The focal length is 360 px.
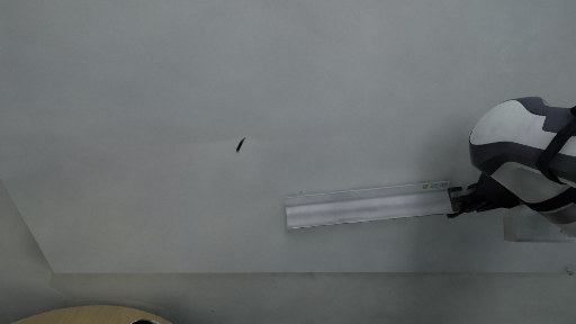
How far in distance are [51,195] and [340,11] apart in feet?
1.947

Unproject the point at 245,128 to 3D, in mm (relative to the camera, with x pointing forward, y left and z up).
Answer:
(588, 69, 54)

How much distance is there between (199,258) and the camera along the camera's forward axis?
782 millimetres

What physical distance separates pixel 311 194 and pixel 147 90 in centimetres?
33.3

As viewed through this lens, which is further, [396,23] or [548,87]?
[548,87]

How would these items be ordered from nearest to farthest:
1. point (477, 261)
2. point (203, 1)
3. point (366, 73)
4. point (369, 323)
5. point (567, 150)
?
point (567, 150)
point (203, 1)
point (366, 73)
point (477, 261)
point (369, 323)

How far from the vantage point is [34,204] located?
26.45 inches

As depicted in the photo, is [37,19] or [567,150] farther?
[37,19]

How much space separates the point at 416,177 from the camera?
0.662m

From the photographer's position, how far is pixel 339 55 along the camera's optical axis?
519 millimetres

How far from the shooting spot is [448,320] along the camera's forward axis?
1.034 metres

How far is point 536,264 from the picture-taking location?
32.89 inches

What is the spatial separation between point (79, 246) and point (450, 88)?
765mm

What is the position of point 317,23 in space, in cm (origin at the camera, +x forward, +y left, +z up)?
(49.0, -4.0, 18.8)

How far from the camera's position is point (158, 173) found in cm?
63.8

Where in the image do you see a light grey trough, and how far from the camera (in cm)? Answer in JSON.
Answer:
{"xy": [321, 214], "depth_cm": 68.2}

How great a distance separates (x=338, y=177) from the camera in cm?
65.6

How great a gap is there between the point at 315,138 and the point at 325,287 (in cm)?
47.4
